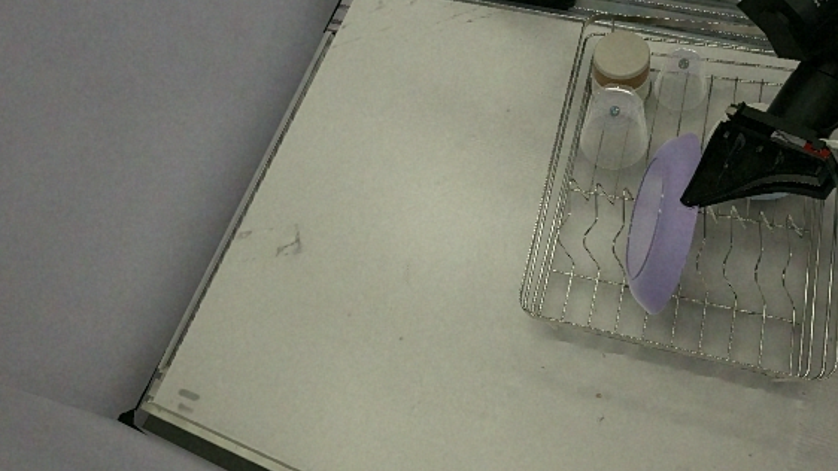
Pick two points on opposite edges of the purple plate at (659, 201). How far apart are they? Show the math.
Real size ≈ 18.1 cm
Edges: (644, 306), (682, 134)
Size in the image = √((682 − 644)² + (306 − 134)²) = 176 px
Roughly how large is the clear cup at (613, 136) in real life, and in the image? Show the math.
Real size ≈ 10.9 cm
Edges: (613, 83), (613, 169)
Size in the image = 169 − 83 = 86 px
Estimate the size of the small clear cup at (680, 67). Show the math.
Real size ≈ 8.5 cm
Edges: (680, 43), (680, 110)
Size in the image = 110 − 43 = 67 px
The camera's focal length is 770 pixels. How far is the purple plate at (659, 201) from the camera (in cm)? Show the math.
Depth = focal length × real size ÷ size in the image = 770 × 18.1 ÷ 176 = 79.2 cm
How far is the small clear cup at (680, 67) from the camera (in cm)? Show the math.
Depth = focal length × real size ÷ size in the image = 770 × 8.5 ÷ 67 = 97.7 cm
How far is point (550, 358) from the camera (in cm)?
88.5
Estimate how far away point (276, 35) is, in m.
1.13
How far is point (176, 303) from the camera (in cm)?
103.6
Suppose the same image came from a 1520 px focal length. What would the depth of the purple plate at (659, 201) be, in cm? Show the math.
Depth = focal length × real size ÷ size in the image = 1520 × 18.1 ÷ 176 = 156.3 cm
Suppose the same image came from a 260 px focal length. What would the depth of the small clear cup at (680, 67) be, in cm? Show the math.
Depth = focal length × real size ÷ size in the image = 260 × 8.5 ÷ 67 = 33.0 cm
